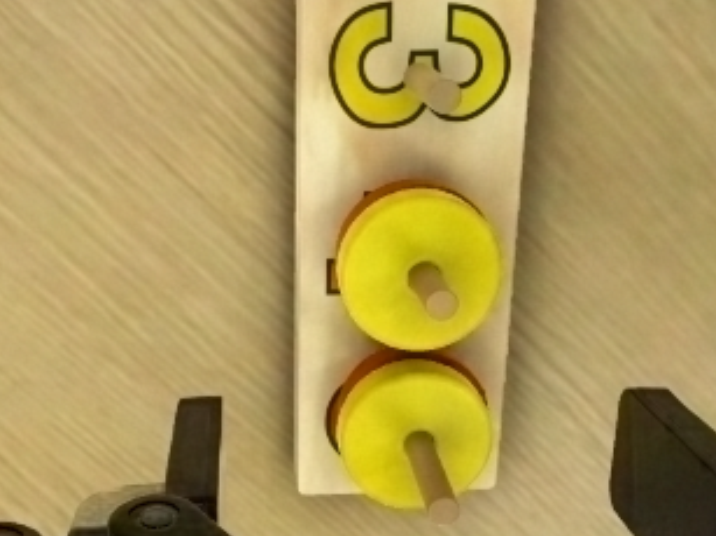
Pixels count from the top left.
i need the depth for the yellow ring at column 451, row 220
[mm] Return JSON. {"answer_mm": 224}
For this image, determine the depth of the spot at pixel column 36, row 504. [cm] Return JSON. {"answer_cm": 26.6}
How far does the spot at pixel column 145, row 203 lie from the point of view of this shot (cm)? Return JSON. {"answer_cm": 24.8}
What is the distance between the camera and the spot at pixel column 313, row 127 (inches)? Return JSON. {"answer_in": 9.3}
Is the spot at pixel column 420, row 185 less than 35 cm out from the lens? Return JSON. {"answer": true}
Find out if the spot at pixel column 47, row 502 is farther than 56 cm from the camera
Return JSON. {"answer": false}
